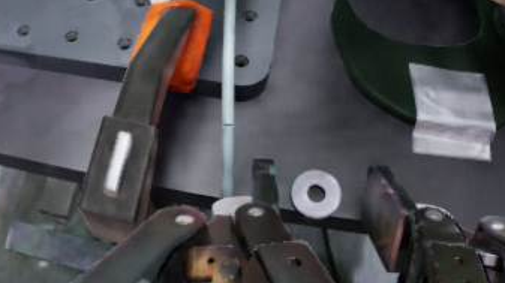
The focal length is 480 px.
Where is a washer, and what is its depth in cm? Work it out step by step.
Pixel: (300, 207)
Edges: (289, 194), (341, 194)
Span in the image = 341 - 289 = 52 px
Actual span ~ 2.1 cm
Depth = focal length * actual span / span in the image = 480 * 2.1 / 52 = 19.4 cm
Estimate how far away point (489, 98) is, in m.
0.195
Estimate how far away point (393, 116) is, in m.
0.199
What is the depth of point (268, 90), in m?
0.207
